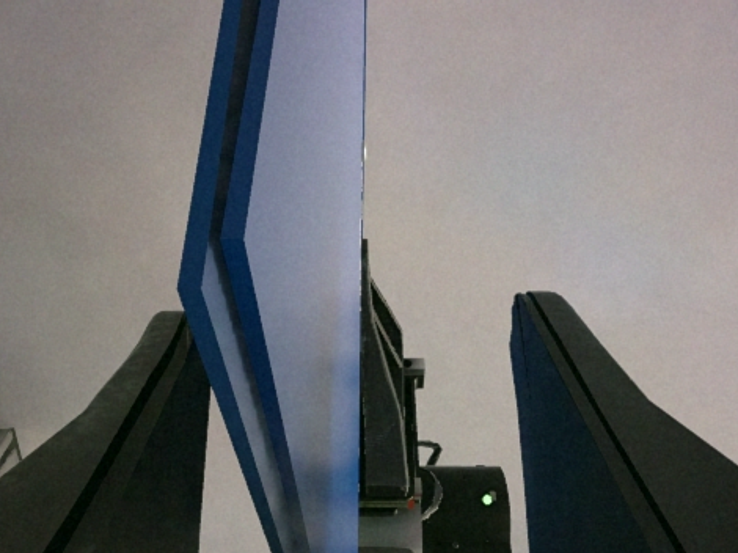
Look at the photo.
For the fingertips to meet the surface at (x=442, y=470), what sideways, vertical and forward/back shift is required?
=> 5.5 cm to the right, 23.7 cm down, 29.3 cm forward
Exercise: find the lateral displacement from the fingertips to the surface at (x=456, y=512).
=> 6.1 cm to the right
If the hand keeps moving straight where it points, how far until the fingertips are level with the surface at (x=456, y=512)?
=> around 26.5 cm
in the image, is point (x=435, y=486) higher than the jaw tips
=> no
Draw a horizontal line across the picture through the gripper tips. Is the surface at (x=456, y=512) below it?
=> yes
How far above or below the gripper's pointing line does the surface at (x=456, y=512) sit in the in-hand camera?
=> 24.7 cm down
